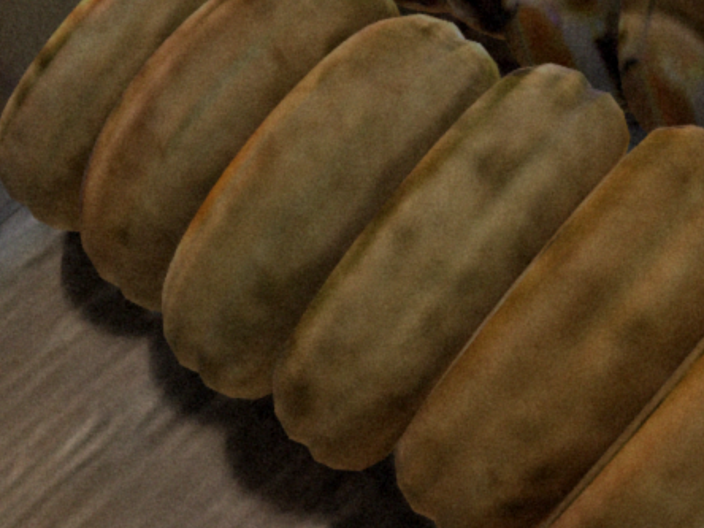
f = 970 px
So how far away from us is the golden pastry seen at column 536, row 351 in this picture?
5.9 inches
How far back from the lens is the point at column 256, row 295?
7.0 inches
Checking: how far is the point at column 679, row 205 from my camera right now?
6.0 inches
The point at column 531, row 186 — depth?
6.4 inches
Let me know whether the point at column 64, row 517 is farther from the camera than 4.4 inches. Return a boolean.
true
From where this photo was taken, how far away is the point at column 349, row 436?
7.0 inches
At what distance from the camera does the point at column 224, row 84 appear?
7.5 inches
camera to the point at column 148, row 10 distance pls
8.4 inches
